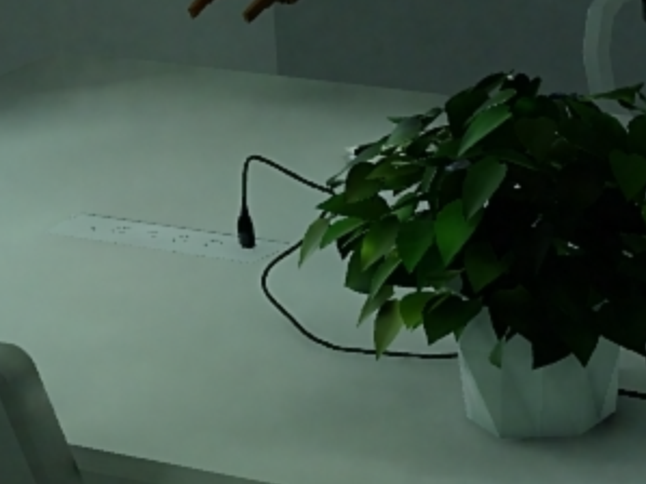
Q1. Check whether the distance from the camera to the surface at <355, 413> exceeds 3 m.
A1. yes

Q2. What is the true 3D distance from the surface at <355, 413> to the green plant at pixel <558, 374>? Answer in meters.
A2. 0.23 m

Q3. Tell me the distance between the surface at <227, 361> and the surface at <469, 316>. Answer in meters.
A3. 0.42 m

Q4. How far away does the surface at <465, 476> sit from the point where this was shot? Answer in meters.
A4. 3.80 m

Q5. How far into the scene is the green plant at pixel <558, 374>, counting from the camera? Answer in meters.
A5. 3.85 m

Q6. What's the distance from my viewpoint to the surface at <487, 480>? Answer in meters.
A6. 3.78 m

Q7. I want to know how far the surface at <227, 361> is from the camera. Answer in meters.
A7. 4.13 m

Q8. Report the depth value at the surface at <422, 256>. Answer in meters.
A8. 3.84 m

